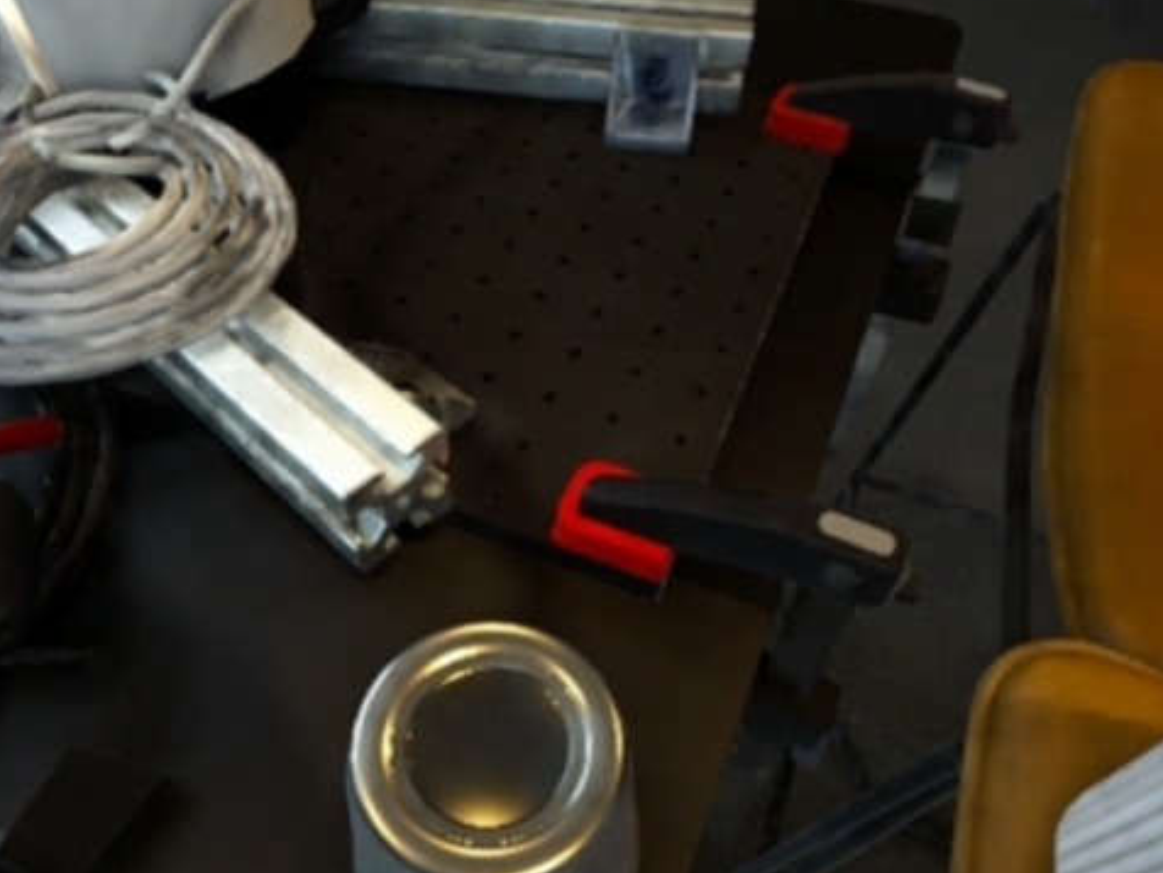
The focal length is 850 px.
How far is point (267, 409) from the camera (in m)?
0.258
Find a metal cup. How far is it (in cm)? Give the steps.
Pixel: (521, 861)
Edges: (352, 823), (632, 799)
Apparent size = sqrt((632 - 352)^2 + (823 - 799)^2) = 281 px
True size: about 5.7 cm
Distance = focal length * true size / apparent size = 850 * 5.7 / 281 = 17.2 cm
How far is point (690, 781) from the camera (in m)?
0.244
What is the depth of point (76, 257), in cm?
28.3
